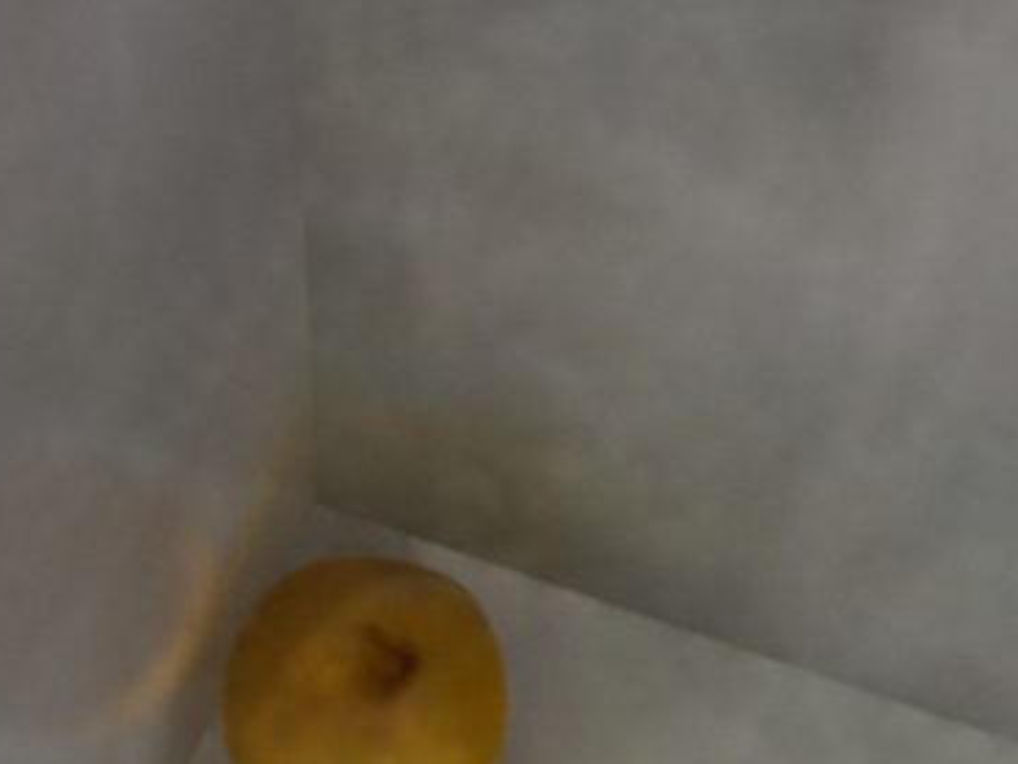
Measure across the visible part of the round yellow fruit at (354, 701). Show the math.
True size ≈ 7.5 cm
Opposite edges: (221, 701), (507, 701)
Size in pixels = 507 − 221 = 286 px
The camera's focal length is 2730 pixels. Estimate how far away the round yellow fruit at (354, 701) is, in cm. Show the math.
Depth = focal length × true size ÷ size in pixels = 2730 × 7.5 ÷ 286 = 71.6 cm
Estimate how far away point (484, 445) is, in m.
0.74
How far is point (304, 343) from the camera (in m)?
0.72
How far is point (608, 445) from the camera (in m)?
0.72
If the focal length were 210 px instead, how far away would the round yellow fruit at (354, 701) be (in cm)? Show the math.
Depth = focal length × true size ÷ size in pixels = 210 × 7.5 ÷ 286 = 5.5 cm
